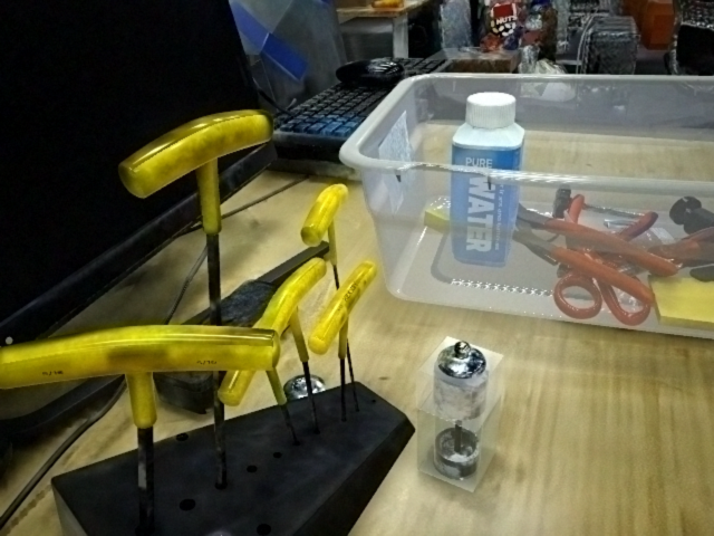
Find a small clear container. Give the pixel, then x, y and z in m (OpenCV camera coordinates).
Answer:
(472, 391), at (0.060, 0.064, 0.310)

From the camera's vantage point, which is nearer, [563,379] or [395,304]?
[563,379]

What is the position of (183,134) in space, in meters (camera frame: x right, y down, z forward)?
(-0.063, -0.048, 0.217)

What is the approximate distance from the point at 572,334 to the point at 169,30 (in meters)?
0.41

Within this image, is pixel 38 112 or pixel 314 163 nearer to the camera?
pixel 38 112

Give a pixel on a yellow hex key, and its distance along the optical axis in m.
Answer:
(287,300), 0.304 m

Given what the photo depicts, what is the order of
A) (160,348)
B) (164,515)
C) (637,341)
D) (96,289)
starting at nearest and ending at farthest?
(160,348)
(164,515)
(96,289)
(637,341)

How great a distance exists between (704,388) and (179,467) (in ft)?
1.14

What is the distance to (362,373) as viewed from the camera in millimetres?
444

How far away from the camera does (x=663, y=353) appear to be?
44.6 cm

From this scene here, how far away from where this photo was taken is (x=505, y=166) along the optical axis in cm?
49.9

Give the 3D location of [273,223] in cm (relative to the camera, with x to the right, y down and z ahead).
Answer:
(-9.2, -4.9, 66.7)

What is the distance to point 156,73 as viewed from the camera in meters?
0.48

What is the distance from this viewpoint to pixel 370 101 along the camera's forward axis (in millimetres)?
836

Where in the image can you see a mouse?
[382,75]

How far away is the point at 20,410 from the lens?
1.406 ft

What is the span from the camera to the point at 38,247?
0.38 m

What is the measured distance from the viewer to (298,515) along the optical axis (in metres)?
0.30

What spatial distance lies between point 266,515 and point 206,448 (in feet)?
0.20

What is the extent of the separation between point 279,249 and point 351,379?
265mm
